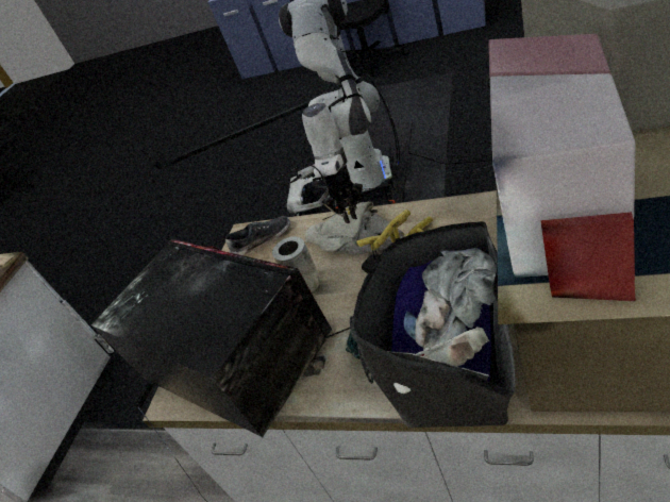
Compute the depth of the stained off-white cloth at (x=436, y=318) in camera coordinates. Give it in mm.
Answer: 1147 mm
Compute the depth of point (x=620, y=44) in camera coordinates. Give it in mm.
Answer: 1124 mm
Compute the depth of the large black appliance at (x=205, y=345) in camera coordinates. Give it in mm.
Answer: 1247 mm
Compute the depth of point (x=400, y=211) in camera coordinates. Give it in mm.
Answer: 1839 mm
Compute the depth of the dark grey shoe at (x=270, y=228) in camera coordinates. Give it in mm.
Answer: 1916 mm
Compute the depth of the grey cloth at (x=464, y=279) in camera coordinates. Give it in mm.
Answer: 1144 mm
